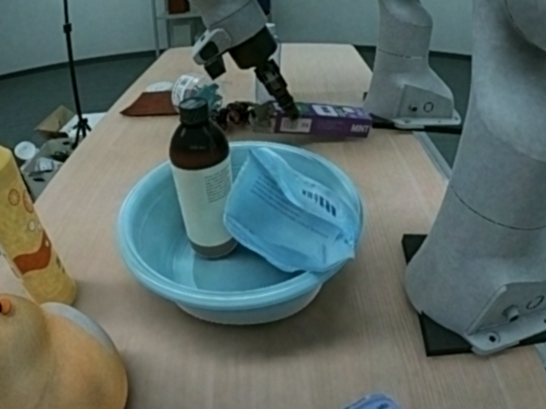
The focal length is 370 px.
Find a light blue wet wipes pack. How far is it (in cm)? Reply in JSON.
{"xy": [280, 219], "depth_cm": 28.6}
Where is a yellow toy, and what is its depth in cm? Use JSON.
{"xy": [59, 373], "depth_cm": 18.3}
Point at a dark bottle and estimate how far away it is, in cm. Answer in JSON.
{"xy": [213, 170], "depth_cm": 35.6}
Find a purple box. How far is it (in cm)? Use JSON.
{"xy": [309, 121], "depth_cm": 64.2}
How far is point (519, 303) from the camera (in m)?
0.329
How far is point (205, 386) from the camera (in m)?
0.298
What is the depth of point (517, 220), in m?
0.272
